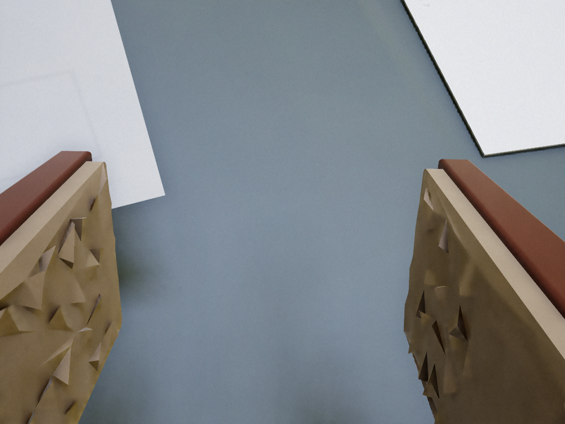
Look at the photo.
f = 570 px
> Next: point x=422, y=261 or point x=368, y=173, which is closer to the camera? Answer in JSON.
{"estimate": "point x=422, y=261"}
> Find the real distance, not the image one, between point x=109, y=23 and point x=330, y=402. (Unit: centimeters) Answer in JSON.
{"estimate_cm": 8.2}
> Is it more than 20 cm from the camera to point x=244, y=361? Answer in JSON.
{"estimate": false}
